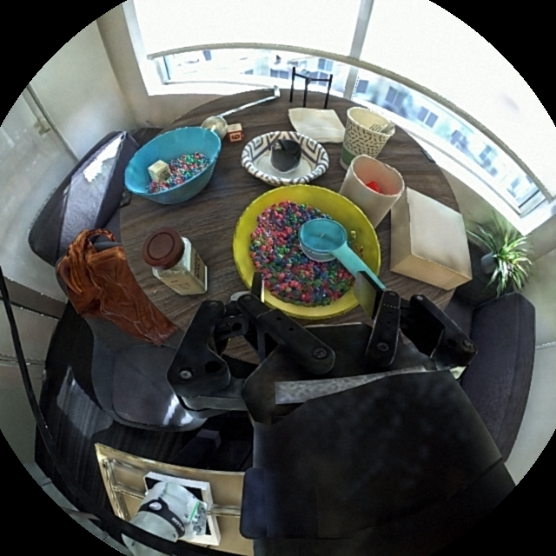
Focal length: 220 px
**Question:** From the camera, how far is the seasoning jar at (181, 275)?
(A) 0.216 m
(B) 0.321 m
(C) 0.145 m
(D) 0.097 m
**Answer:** (A) 0.216 m

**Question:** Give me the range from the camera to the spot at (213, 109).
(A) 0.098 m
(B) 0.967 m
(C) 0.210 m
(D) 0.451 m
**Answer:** (D) 0.451 m

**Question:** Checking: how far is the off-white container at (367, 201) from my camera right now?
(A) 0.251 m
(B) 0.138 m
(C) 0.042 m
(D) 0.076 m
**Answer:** (A) 0.251 m

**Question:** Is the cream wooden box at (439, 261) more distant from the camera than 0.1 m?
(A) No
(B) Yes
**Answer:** (B) Yes

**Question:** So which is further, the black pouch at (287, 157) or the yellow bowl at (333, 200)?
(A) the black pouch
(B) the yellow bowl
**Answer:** (A) the black pouch

